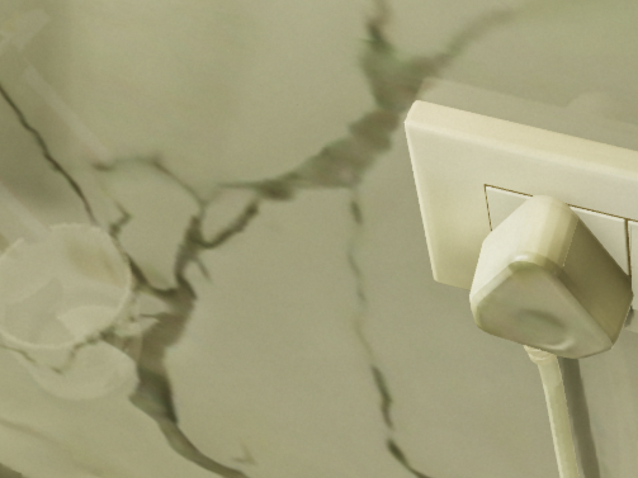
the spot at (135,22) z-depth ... 765mm
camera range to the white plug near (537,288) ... 735mm
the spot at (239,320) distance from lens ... 906mm
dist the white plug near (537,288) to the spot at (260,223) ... 137mm
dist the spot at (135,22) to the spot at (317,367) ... 197mm
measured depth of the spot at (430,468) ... 947mm
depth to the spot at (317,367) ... 913mm
